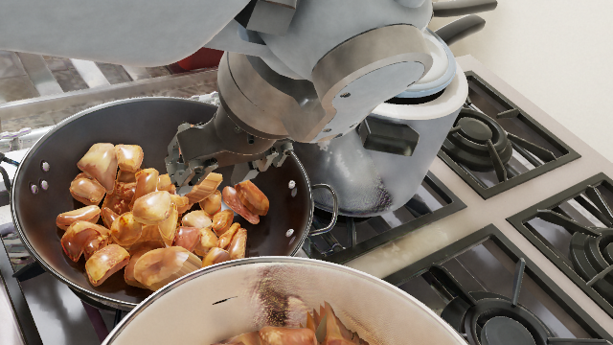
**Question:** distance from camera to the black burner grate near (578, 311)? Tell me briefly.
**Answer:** Close to 797 millimeters.

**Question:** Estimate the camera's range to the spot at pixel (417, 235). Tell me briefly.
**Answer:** The camera is 852 millimeters from the spot at pixel (417, 235).

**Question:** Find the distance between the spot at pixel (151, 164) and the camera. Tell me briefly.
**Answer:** I'd estimate 782 millimeters.

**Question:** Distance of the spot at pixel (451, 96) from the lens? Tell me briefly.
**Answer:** 749 millimeters.

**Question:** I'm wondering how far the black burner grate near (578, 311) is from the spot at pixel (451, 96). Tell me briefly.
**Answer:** Approximately 355 millimeters.

